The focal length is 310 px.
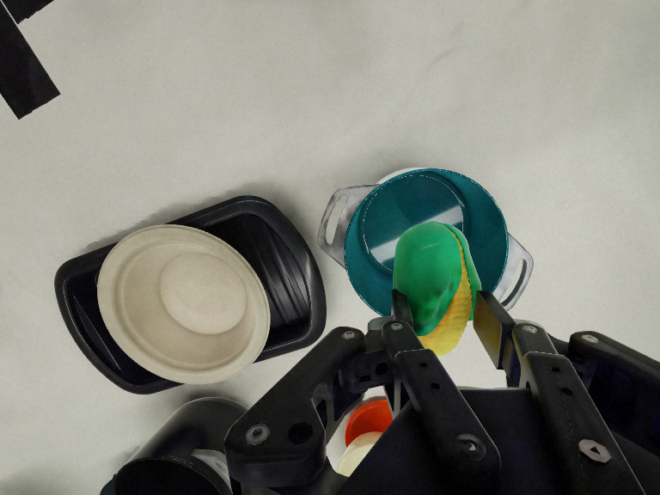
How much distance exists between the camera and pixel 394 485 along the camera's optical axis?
63mm

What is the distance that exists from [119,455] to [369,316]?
14.43 inches

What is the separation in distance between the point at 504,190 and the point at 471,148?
1.89 inches

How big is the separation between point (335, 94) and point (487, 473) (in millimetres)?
272

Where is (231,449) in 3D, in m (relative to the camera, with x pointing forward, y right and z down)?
(0.074, -0.021, 0.046)

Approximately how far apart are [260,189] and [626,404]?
0.281 m

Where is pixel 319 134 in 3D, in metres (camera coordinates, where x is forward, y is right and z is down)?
(0.277, -0.007, -0.099)

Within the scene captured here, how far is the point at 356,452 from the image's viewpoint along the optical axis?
349mm

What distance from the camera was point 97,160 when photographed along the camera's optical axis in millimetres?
316

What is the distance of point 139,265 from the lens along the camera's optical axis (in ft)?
1.022

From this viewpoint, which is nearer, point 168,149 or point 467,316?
point 467,316

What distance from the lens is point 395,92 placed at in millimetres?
257

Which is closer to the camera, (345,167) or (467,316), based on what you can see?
(467,316)

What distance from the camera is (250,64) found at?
0.888 ft

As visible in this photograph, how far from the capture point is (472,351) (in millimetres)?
310

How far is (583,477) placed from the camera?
0.055 m

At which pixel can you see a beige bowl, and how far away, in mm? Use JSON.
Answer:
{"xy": [149, 290], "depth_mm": 334}

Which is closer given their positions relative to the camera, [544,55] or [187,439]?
[544,55]
